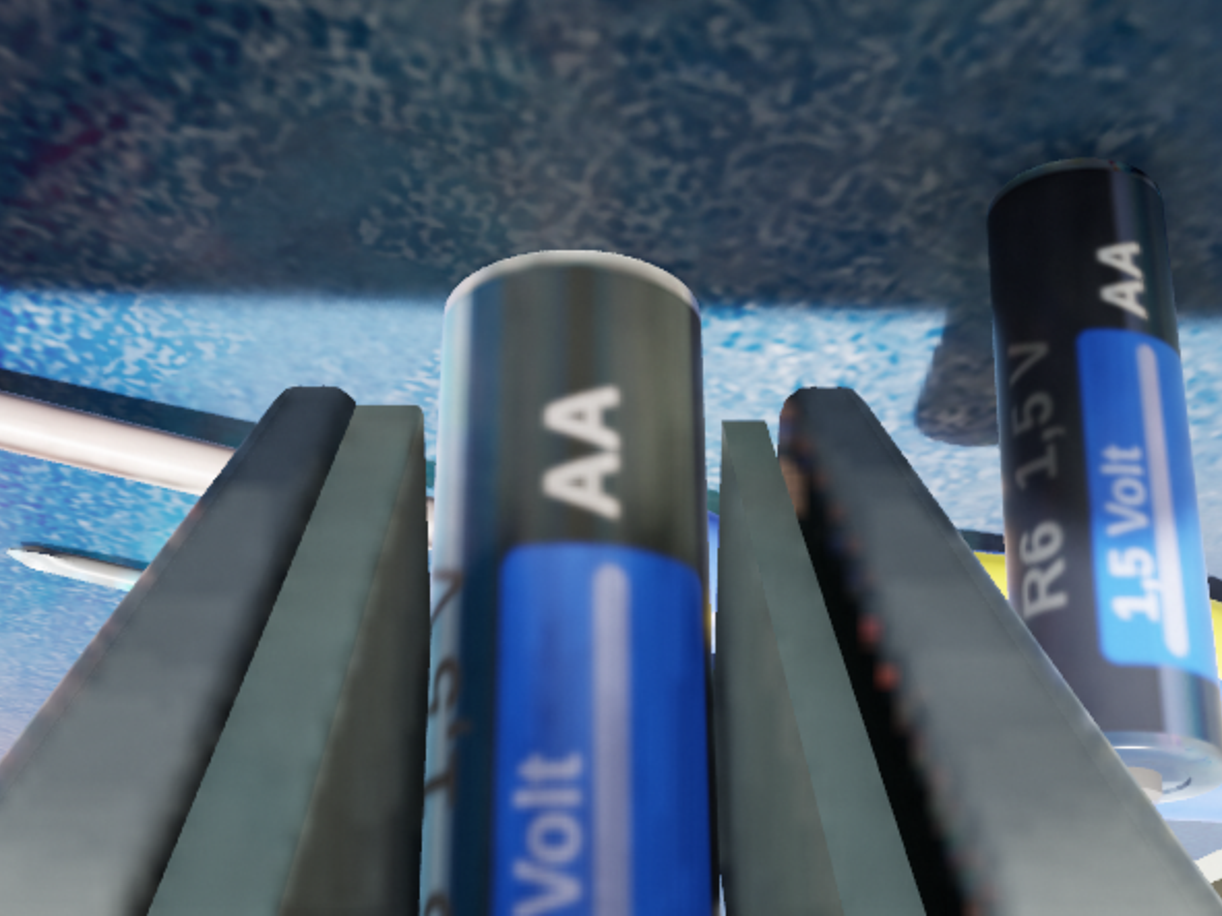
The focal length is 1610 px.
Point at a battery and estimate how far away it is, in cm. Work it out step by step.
Location: (1101, 507)
Edges: (1003, 495), (1194, 472)
Size in pixels = √((1194 − 1003)² + (495 − 472)²) = 192 px
Physical size ≈ 1.4 cm
Distance from the camera = focal length × physical size / size in pixels = 1610 × 1.4 / 192 = 11.7 cm
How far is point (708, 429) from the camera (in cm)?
17.4
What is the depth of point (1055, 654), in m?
0.11
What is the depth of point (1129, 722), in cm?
10.7
